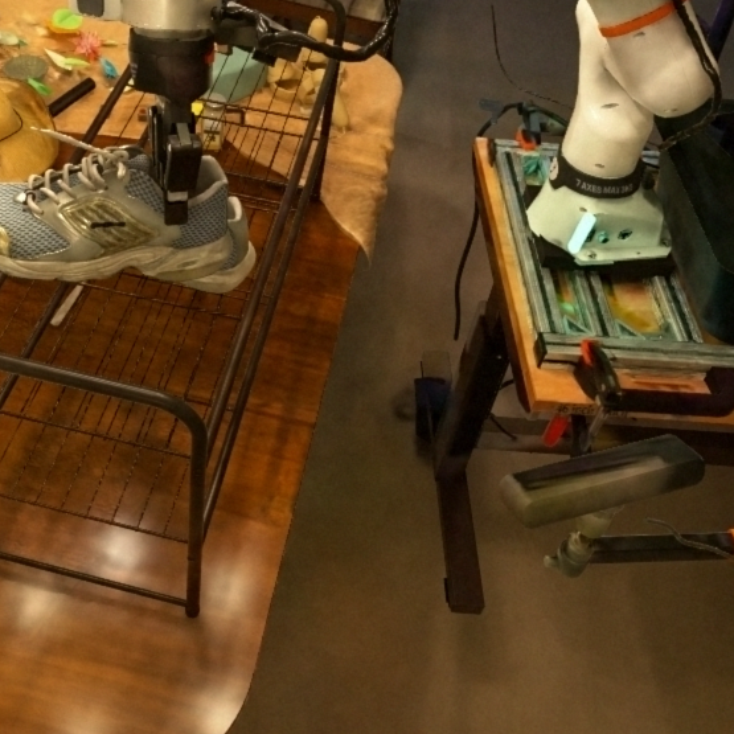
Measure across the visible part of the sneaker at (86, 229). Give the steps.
Physical size ≈ 12.6 cm
Edges: (78, 282), (100, 149)
Size in the image = √((100 - 78)² + (282 - 149)²) = 135 px
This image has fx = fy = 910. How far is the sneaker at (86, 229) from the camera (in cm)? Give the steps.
Distance from the camera = focal length × physical size / size in the image = 910 × 12.6 / 135 = 84.9 cm
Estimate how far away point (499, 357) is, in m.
1.618
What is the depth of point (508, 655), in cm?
187.7
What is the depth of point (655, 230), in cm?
140.2
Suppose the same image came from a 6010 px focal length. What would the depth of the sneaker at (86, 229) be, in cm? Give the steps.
Distance from the camera = focal length × physical size / size in the image = 6010 × 12.6 / 135 = 560.9 cm
